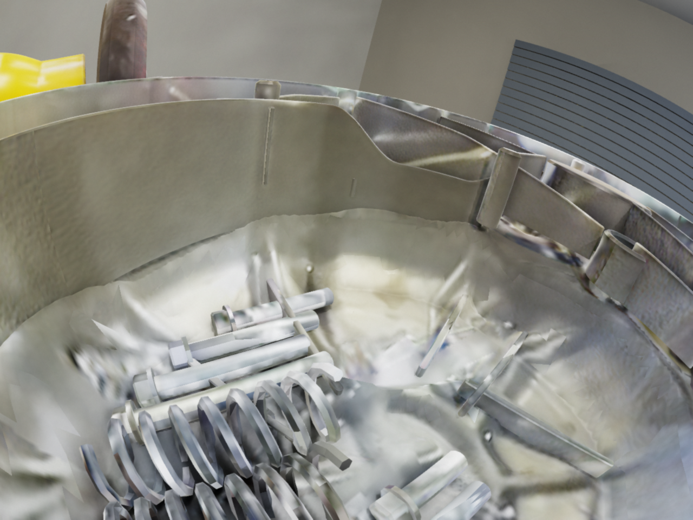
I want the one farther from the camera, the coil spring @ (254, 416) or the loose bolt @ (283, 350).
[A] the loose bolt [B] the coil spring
A

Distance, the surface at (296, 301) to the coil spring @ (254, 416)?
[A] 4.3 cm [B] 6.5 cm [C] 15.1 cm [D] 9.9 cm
A

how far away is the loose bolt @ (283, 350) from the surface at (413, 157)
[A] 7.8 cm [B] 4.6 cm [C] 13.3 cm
A

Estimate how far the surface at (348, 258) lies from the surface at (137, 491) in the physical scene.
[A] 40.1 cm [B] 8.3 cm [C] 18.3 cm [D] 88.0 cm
B

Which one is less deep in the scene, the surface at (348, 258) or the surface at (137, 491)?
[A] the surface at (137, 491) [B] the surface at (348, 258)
A

